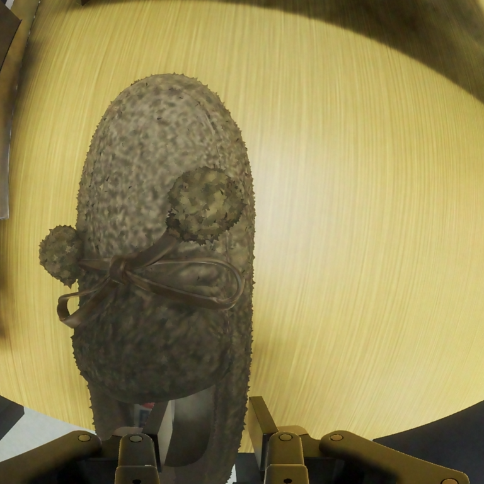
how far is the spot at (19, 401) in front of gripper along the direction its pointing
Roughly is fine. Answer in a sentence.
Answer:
The approach depth from the fingertips to the spot at (19, 401) is about 7 cm.
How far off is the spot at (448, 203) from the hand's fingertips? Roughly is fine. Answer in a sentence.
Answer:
The gap from the gripper tips to the spot at (448, 203) is around 24 cm.
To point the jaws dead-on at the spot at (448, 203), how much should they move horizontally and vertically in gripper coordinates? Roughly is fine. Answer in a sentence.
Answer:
In the tool frame, pointing the fingers straight at the spot at (448, 203) calls for a shift of 20 cm right and 13 cm up.
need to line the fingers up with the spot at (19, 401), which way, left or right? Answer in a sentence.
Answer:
The side of the gripper that the spot at (19, 401) is on is the left.
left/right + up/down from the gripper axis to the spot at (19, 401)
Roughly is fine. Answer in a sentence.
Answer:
The alignment correction needed for the spot at (19, 401) in the end effector's frame is 18 cm left and 5 cm down.
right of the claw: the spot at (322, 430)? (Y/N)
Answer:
Y
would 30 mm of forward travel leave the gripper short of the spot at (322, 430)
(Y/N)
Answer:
Y
